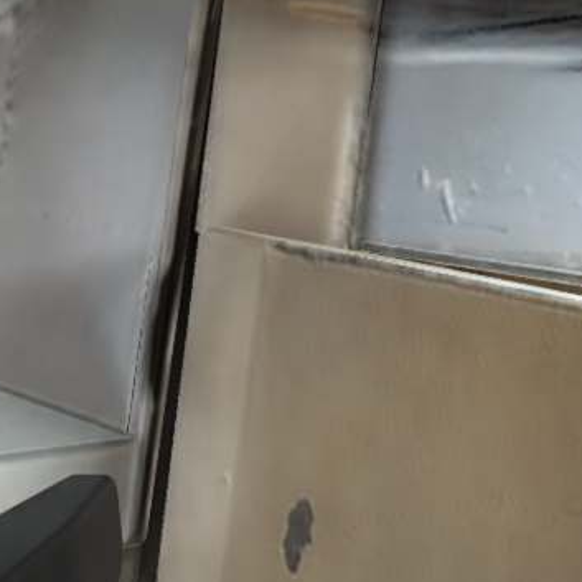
hmm, the spot at pixel (307, 319)... left of my hand or right? Answer: Left.
Which way should you move, and how far in each direction, so you point directly at the spot at pixel (380, 579)? Round it. Answer: Left by 0 cm / down by 2 cm.
Estimate how much forward motion is left before the fingertips come level with the spot at pixel (307, 319). Round it. Answer: 4 cm.
